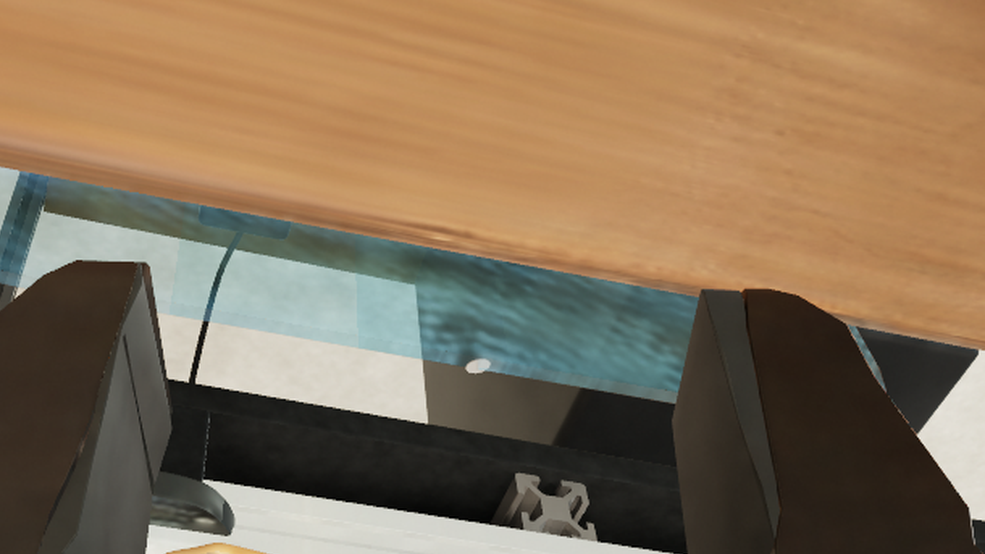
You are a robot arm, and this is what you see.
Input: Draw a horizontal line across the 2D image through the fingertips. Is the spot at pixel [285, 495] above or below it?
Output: below
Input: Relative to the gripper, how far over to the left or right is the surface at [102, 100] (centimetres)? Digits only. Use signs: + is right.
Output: -5.1
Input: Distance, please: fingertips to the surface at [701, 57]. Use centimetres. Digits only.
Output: 10.5
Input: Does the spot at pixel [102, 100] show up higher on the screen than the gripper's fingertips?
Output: yes
